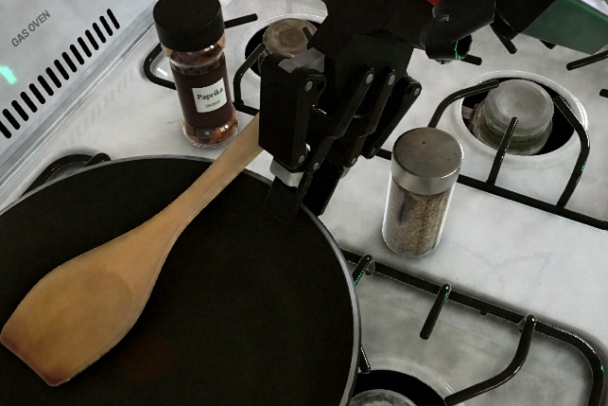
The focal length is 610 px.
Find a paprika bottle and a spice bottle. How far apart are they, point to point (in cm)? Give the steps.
Paprika bottle: at (193, 80), depth ≈ 46.4 cm
Spice bottle: at (415, 222), depth ≈ 41.8 cm
Difference across the image ≈ 19.5 cm
Depth difference = 46.4 - 41.8 = 4.6 cm
Straight-line distance = √(difference across the image² + depth difference²) = √(19.5² + 4.6²) = 20.0 cm
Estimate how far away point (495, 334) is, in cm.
43.7
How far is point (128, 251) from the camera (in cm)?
39.6
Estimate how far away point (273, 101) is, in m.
0.316
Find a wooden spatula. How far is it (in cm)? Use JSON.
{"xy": [72, 322], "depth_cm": 38.9}
